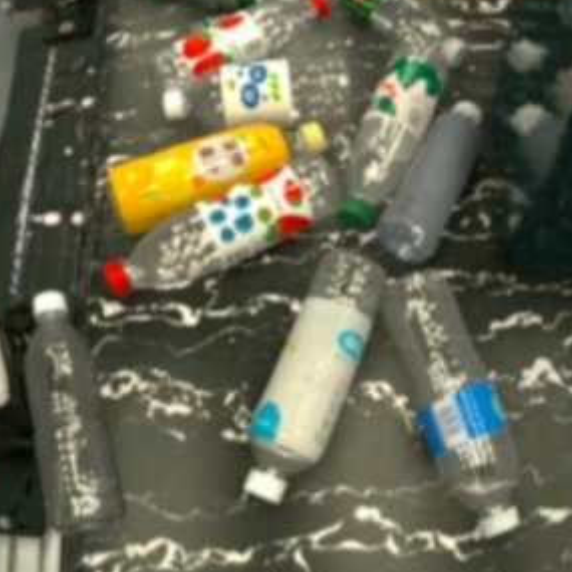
lens-to-point at 420,229 distance	54.0 cm.
sensor-to-plastic bottle seen at 171,251 distance	53.8 cm.
the grey-blue bottle seen at 404,215 depth (from camera)	54.5 cm.
depth to the point at 245,446	52.4 cm.
depth order the point at 352,352 vs the point at 15,147 - farther	The point at 15,147.
distance from the plastic bottle seen at 171,251 to the point at 15,147	28.6 cm.
foreground pick, the point at 522,159 vs the point at 1,79	The point at 522,159.
the point at 1,79 to the grey-blue bottle seen at 404,215 straight line	55.0 cm.
